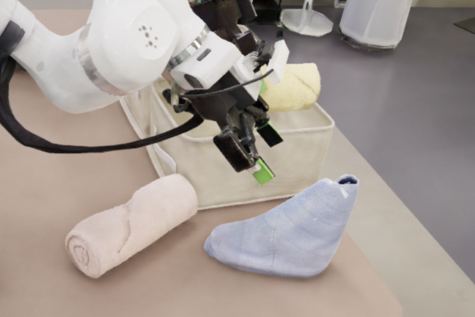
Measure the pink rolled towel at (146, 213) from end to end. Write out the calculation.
Physical span: about 22.6 cm
Endpoints: (71, 260), (192, 185)
Span in the image = sqrt((192 - 71)^2 + (260 - 185)^2) = 142 px
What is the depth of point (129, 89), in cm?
78.2
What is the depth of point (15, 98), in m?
1.35
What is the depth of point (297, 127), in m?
1.30
